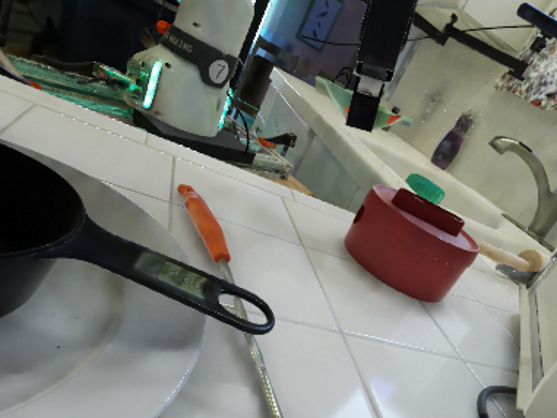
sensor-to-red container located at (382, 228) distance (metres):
0.363
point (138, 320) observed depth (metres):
0.175
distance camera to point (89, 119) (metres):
0.408
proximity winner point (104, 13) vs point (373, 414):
point (373, 414)
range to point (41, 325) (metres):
0.167
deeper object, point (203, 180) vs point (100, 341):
point (203, 180)
